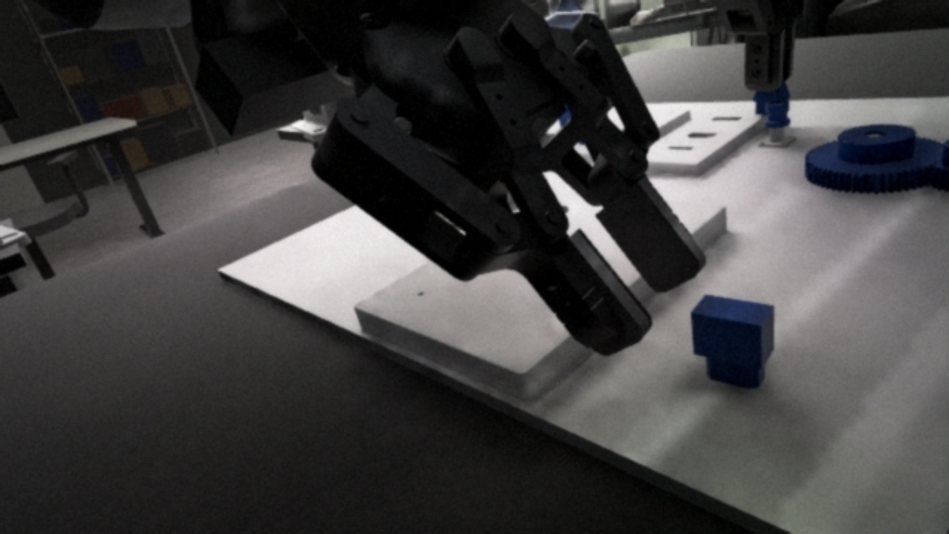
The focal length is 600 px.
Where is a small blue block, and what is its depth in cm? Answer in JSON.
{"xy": [734, 330], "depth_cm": 18.1}
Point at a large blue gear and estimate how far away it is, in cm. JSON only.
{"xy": [857, 174], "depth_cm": 29.4}
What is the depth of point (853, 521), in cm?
14.3
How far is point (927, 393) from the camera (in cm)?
17.3
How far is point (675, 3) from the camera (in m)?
1.364
